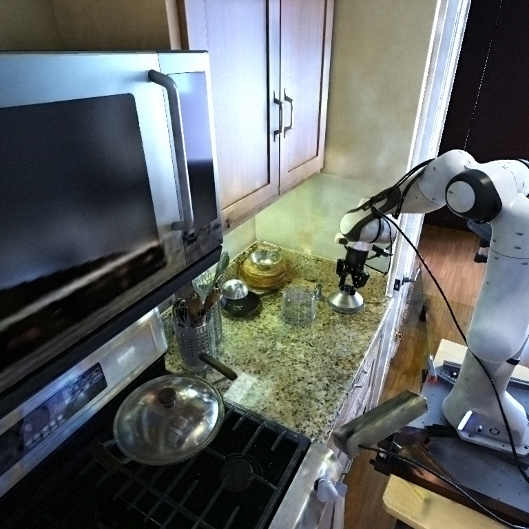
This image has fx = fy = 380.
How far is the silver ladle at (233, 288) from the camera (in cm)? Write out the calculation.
True size ≈ 6.6 cm
Edge pixels: (233, 279), (233, 299)
Size in pixels = 299 - 279 = 20 px
Distance from the camera = focal length × true size / size in pixels = 380 × 6.6 / 20 = 125.4 cm
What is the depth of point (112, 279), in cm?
57.1
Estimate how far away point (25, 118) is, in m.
0.409
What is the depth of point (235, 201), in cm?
96.6
